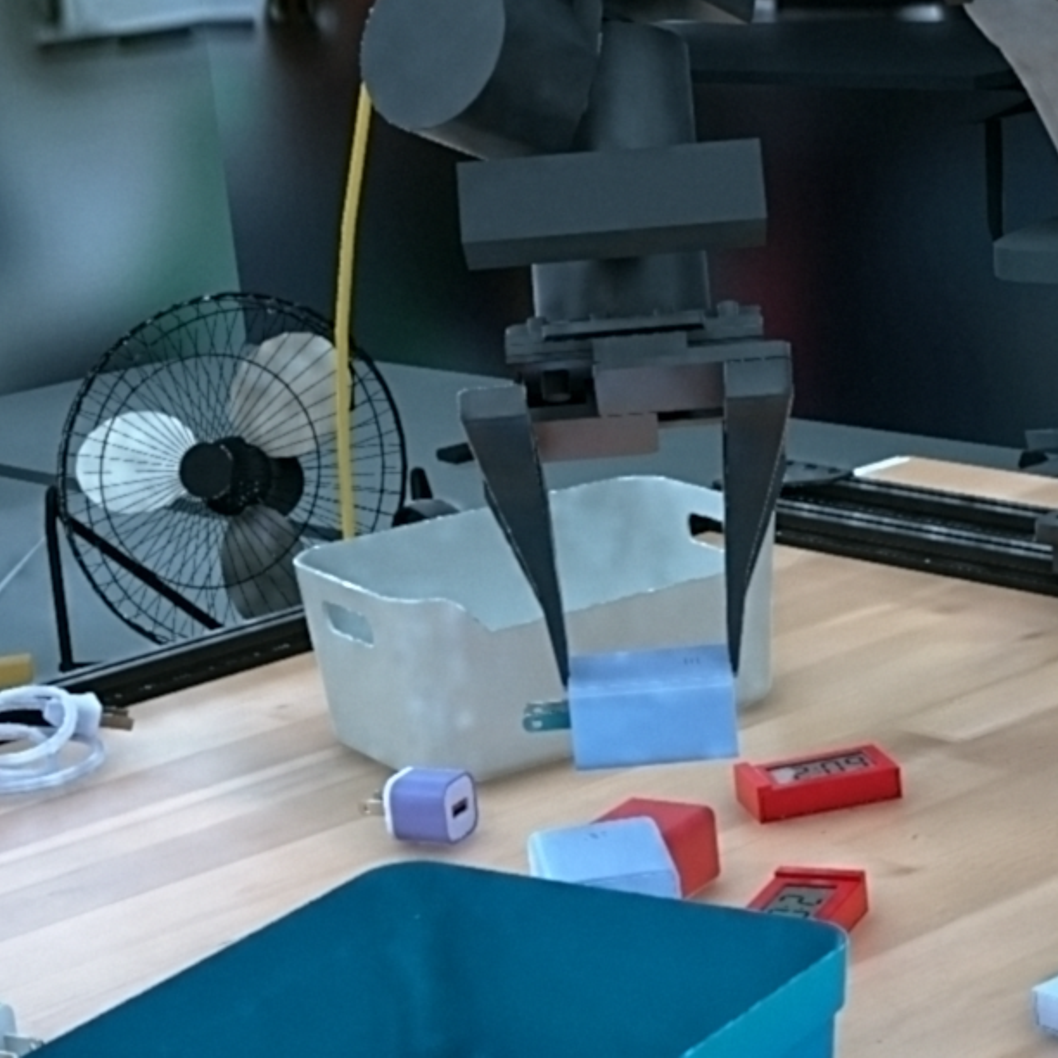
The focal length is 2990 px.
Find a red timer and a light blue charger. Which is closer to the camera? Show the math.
Red timer: at (780, 803), depth ≈ 119.0 cm
Light blue charger: at (656, 720), depth ≈ 97.2 cm
Compare the depths: 97.2 < 119.0
Closer to the camera: light blue charger
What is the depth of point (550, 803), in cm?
124.4
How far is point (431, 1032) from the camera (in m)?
0.990
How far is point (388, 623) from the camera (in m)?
1.258
